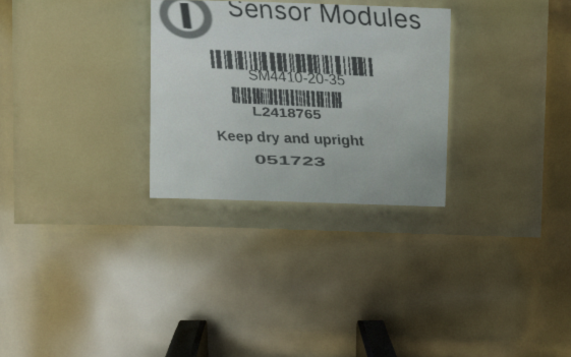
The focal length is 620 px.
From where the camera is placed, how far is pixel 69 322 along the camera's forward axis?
16.0cm

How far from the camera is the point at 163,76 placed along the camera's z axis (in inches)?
6.16

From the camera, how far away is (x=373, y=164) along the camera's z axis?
15.8 centimetres

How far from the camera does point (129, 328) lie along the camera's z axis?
0.159 metres

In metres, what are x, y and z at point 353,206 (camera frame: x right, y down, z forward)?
(0.017, 0.007, 0.158)

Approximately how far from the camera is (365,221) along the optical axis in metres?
0.158

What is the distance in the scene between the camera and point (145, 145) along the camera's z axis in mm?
157

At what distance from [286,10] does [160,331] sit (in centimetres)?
8.8

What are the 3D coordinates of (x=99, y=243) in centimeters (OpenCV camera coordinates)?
(-4.8, 1.7, 15.8)

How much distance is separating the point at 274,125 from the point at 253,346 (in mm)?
57

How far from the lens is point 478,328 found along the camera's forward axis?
0.523 ft

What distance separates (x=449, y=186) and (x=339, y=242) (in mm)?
32

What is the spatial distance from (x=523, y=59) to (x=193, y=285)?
0.102 m

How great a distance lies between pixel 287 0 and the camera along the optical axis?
157 mm

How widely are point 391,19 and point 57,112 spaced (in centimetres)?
8.8

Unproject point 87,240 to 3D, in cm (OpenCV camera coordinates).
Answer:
(-5.1, 1.6, 15.8)

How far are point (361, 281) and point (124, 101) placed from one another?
0.249 ft

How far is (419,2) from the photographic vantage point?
0.157 metres
